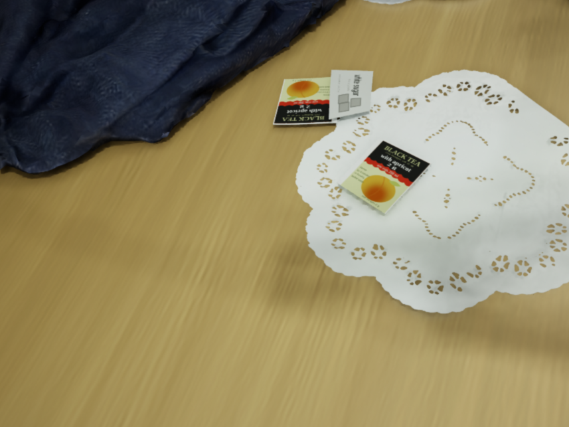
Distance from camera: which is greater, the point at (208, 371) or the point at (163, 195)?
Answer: The point at (163, 195).
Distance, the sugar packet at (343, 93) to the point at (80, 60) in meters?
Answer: Roughly 0.244 metres.
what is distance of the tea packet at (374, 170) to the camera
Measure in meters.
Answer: Roughly 0.615 metres.
